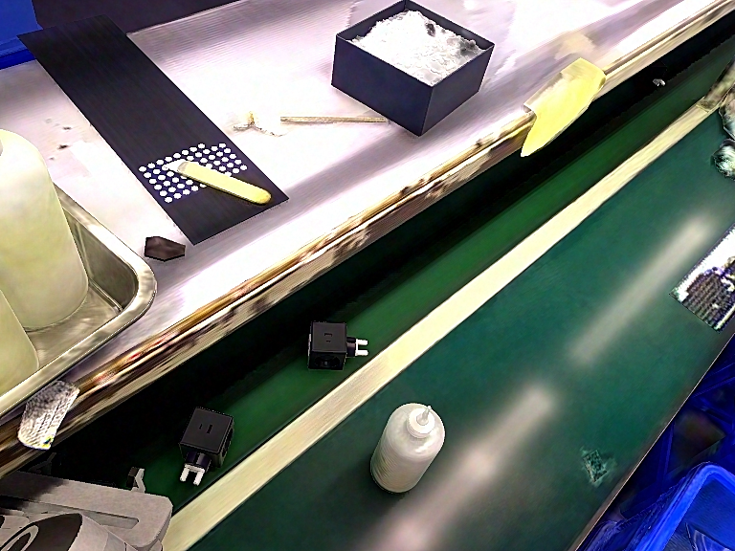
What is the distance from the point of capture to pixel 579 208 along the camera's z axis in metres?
1.274

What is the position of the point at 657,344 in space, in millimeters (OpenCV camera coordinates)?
(539, 129, 1086)

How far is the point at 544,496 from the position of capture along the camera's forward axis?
0.874m

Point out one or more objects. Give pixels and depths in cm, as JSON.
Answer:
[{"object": "dark open box", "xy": [395, 93], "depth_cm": 67.5}, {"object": "white squeeze bottle", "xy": [408, 465], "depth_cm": 74.7}, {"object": "thin rectangular sheet", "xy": [163, 124], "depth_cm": 63.7}, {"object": "black socket cube", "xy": [206, 449], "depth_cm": 77.8}]

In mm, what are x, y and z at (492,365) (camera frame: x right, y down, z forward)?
(213, 154, 1000)

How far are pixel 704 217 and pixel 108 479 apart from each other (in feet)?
4.292

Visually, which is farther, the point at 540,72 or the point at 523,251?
the point at 523,251

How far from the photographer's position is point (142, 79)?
67.7cm

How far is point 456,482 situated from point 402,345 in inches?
9.26

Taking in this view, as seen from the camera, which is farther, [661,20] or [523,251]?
[523,251]

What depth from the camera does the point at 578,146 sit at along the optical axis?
1.419 meters

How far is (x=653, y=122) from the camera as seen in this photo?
1535 millimetres

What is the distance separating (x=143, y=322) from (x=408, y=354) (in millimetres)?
560

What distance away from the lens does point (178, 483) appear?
0.802 meters

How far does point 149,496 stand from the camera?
65.6 cm

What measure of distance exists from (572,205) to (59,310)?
3.551ft

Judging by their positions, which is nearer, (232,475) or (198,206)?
(198,206)

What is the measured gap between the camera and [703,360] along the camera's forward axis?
108.1cm
